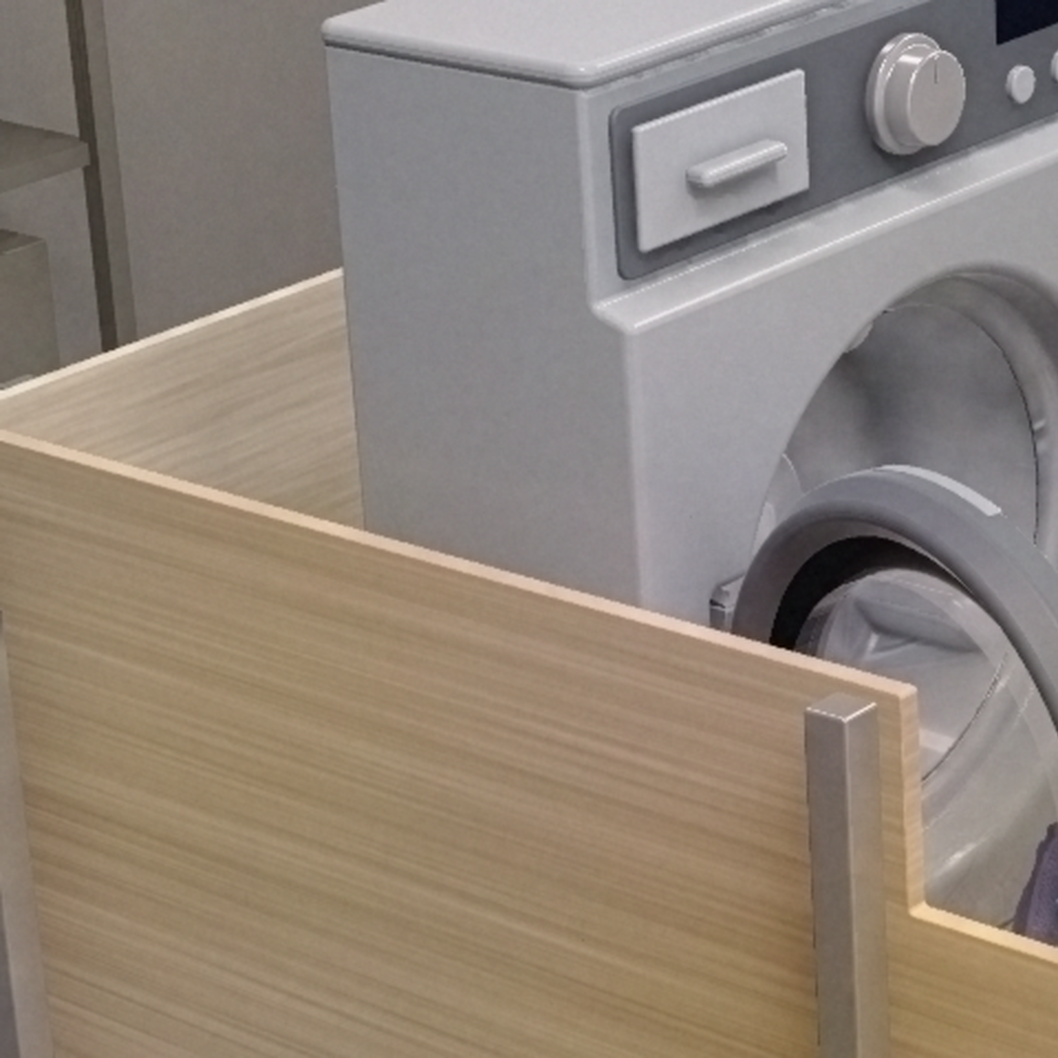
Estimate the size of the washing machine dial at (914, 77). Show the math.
Physical span ~ 4.9 cm
Edges: (914, 33), (914, 152)
Span in pixels = 152 - 33 = 119 px
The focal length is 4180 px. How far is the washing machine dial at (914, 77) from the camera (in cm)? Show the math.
Distance from the camera = focal length * physical span / span in pixels = 4180 * 4.9 / 119 = 172.1 cm
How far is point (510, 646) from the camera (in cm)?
161.4
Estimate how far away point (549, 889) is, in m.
1.642
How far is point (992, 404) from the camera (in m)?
1.865
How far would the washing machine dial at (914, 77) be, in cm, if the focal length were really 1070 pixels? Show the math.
Distance from the camera = focal length * physical span / span in pixels = 1070 * 4.9 / 119 = 44.1 cm
